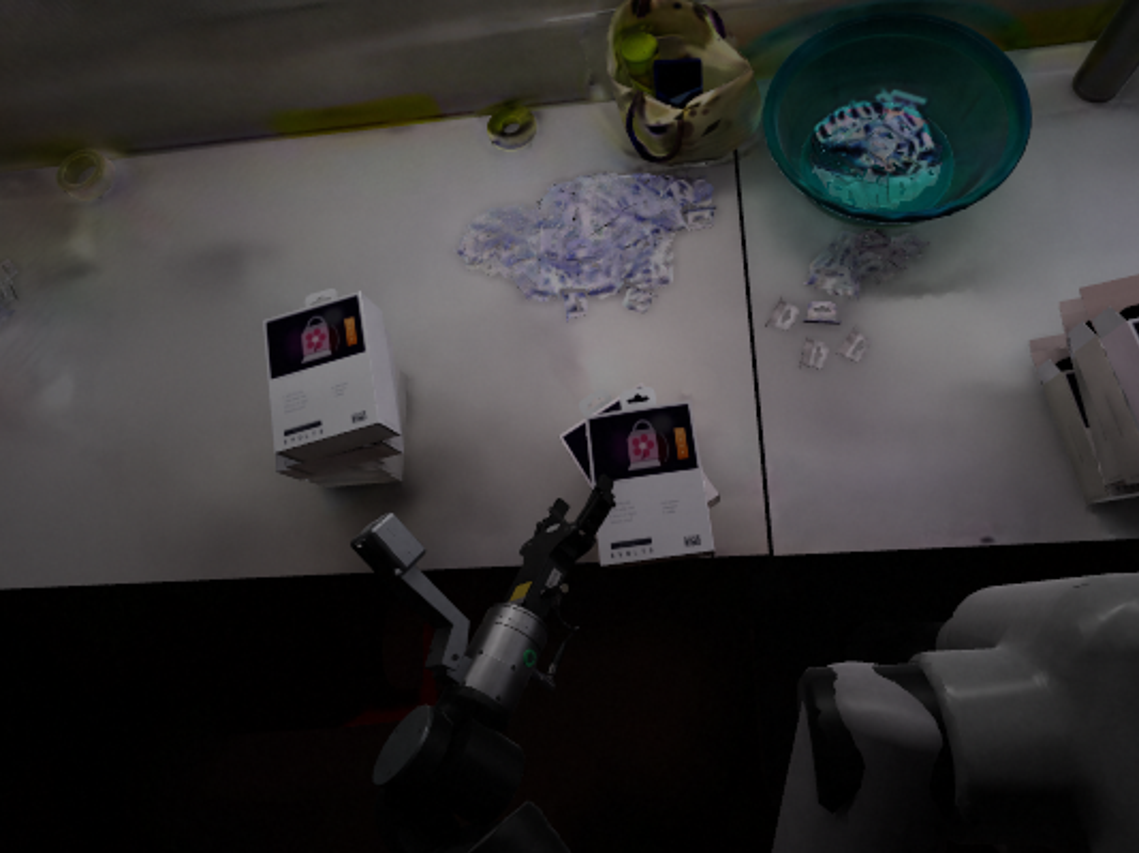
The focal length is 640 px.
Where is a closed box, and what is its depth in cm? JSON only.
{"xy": [659, 499], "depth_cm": 66.4}
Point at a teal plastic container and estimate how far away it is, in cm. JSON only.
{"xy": [885, 69], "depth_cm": 96.2}
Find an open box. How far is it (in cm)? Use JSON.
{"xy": [1108, 405], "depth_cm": 71.3}
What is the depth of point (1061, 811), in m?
0.321
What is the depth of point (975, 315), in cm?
88.7
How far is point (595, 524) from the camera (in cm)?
59.8
